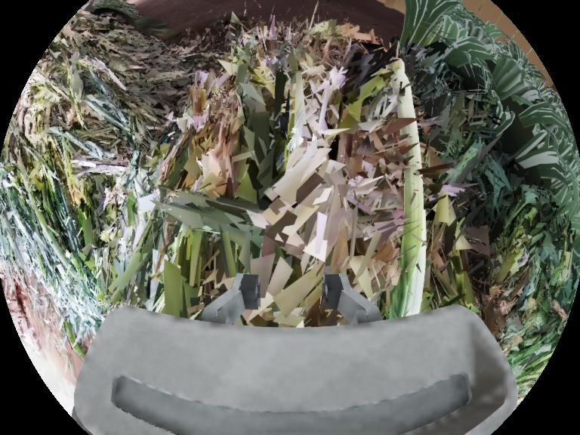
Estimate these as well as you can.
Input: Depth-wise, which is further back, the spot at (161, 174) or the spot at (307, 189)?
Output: The spot at (161, 174)
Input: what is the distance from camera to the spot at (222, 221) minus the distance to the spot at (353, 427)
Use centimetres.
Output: 18.2 cm
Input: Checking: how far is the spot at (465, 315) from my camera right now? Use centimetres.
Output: 6.9 cm
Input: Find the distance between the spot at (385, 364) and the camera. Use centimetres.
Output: 5.8 cm
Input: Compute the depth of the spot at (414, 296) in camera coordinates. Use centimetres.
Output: 18.1 cm
